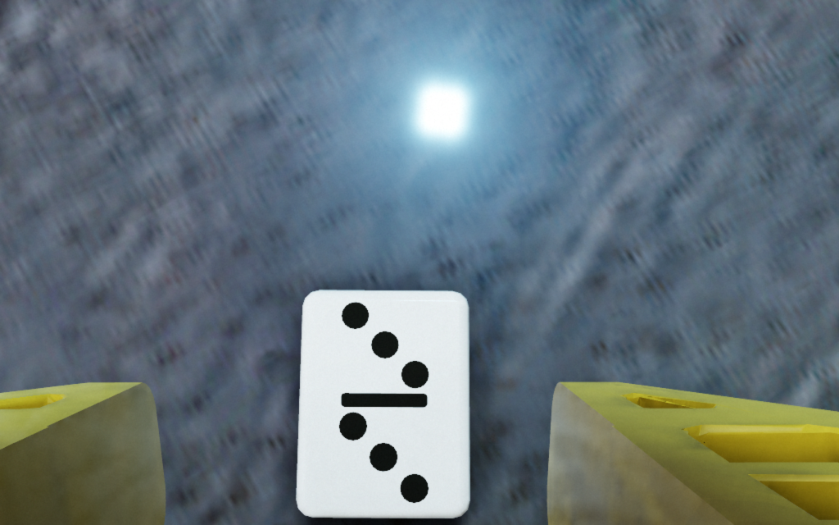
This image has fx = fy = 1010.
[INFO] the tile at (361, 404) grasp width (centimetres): 2.2
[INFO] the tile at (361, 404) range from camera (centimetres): 12.8
